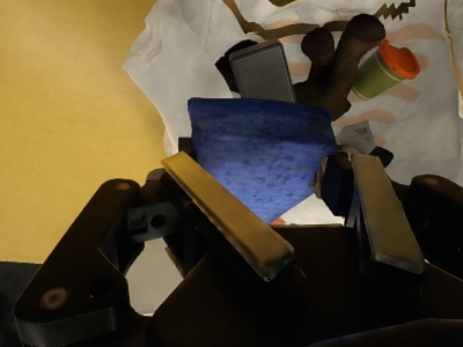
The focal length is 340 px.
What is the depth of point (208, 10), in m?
0.257
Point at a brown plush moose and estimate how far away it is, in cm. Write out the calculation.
Location: (335, 81)
Edge pixels: (301, 43), (357, 70)
Size in the image = √((357 − 301)² + (70 − 43)²) = 62 px
True size ≈ 6.4 cm
Depth = focal length × true size / size in the image = 340 × 6.4 / 62 = 35.1 cm
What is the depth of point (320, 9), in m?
0.307
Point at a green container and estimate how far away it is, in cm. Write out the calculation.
Location: (375, 81)
Edge pixels: (356, 94), (388, 66)
Size in the image = √((388 − 356)² + (94 − 66)²) = 43 px
True size ≈ 4.5 cm
Depth = focal length × true size / size in the image = 340 × 4.5 / 43 = 35.6 cm
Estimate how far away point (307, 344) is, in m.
0.066
